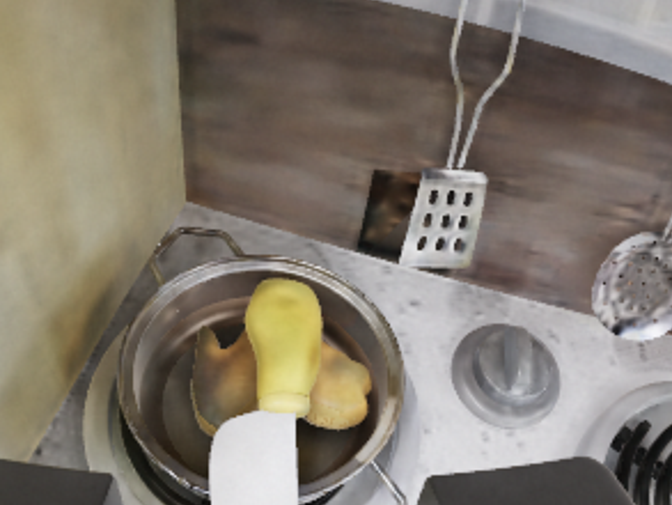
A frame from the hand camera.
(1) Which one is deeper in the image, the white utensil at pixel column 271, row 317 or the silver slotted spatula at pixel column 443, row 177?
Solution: the silver slotted spatula
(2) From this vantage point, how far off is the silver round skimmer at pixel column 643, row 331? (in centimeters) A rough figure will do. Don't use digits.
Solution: twenty-four centimetres
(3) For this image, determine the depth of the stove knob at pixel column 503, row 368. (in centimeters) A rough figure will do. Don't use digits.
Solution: twenty-four centimetres
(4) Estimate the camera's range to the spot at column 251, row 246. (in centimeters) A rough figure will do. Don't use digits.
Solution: twenty-nine centimetres
